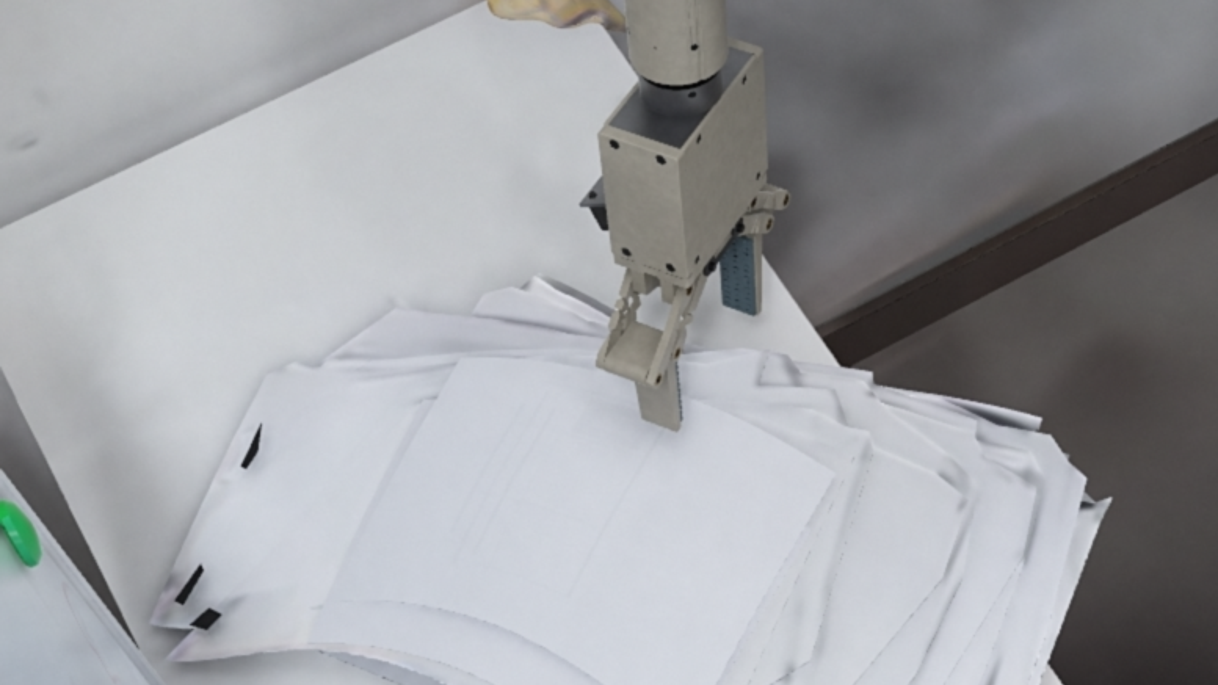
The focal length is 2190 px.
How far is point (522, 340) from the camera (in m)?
1.176
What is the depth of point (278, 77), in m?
1.316
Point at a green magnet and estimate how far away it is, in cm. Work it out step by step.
Position in the image: (32, 550)
Edge pixels: (4, 498), (37, 564)
Size in the image = √((37 − 4)² + (564 − 498)²) = 74 px
Real size ≈ 2.9 cm
Depth = focal length × real size ÷ size in the image = 2190 × 2.9 ÷ 74 = 85.8 cm
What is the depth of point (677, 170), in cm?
94.1
